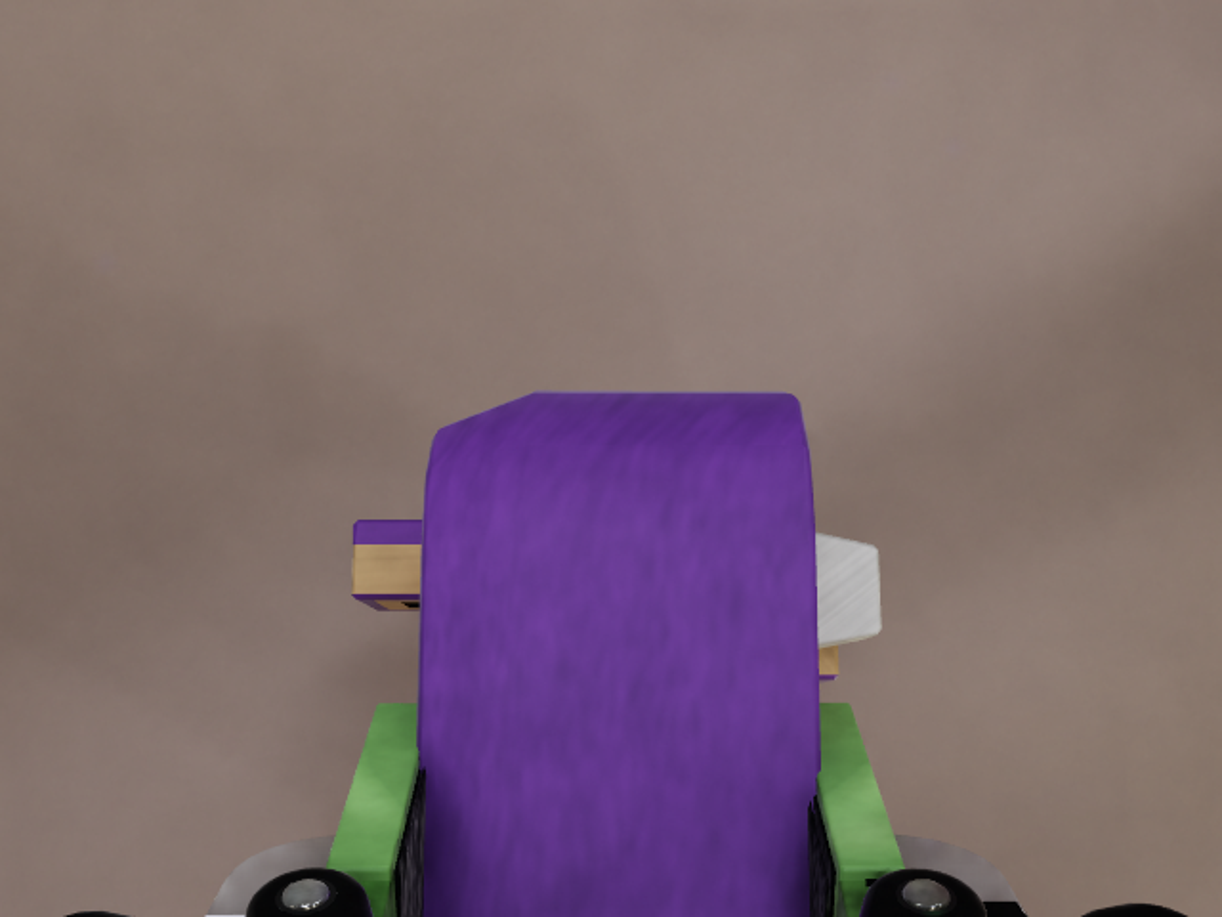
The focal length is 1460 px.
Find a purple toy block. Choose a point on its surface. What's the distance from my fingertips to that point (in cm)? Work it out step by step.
Where the fingertips would meet: at (614, 762), depth: about 19.0 cm
Purple toy block: at (682, 780), depth: about 16.6 cm
Ahead = object depth - fingertip depth = 16.6 - 19.0 = -2.4 cm
Right of the fingertips: about 0.8 cm
Down from the fingertips: about -0.3 cm
Distance = sqrt(ahead^2 + right^2 + down^2) = sqrt((-2.4)^2 + 0.8^2 + (-0.3)^2) = 2.5 cm
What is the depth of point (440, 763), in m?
0.170
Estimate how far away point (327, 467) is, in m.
0.453
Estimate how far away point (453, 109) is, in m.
0.474
